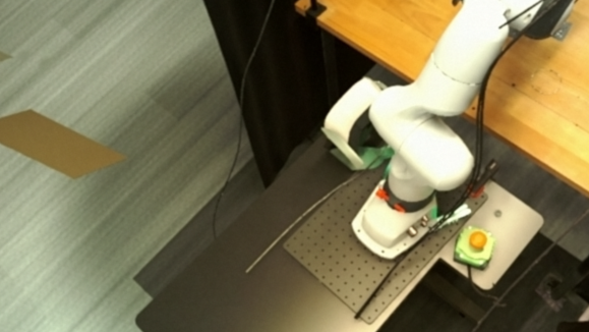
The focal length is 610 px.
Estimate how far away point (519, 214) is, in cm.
155.3
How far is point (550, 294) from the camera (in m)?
2.280
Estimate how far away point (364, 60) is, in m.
2.665
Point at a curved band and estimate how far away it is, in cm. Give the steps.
Position in the image: (340, 117)
Edge pixels: (352, 87), (361, 168)
Apparent size = sqrt((361 - 352)**2 + (168 - 87)**2) = 81 px
True size ~ 20.0 cm
Depth = focal length * true size / apparent size = 610 * 20.0 / 81 = 150.6 cm
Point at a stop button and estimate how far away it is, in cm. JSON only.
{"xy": [474, 242], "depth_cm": 144.9}
